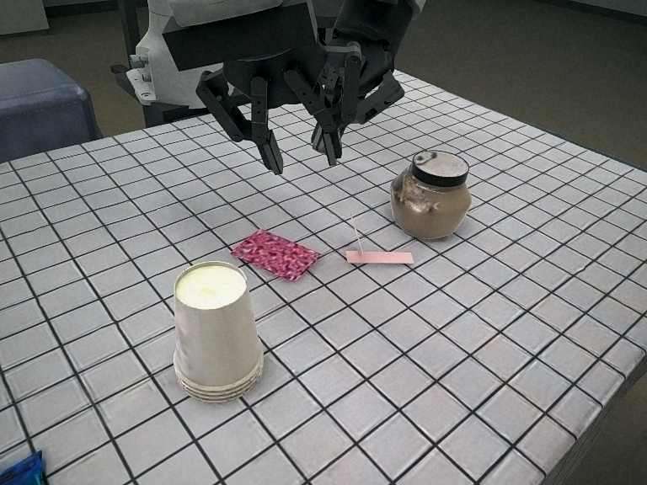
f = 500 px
> What depth would a depth sensor at the camera report for the surface at 574,233?
624 millimetres
> Let me know the depth of the paper cup at 226,399.
399 millimetres
> Estimate how far from the lens the brown jar at 409,203 is.
565 millimetres
> What is the distance between the camera and the pink patterned card at 250,250?
552 millimetres
> How far are the pink paper strip at 382,258 and the paper cup at 226,399 from each other?
237 millimetres
> Can you tell how far the surface at 549,387 is from the camera?
430 millimetres
> camera distance: the surface at 205,453 less than the pink paper strip at 382,258?
Yes
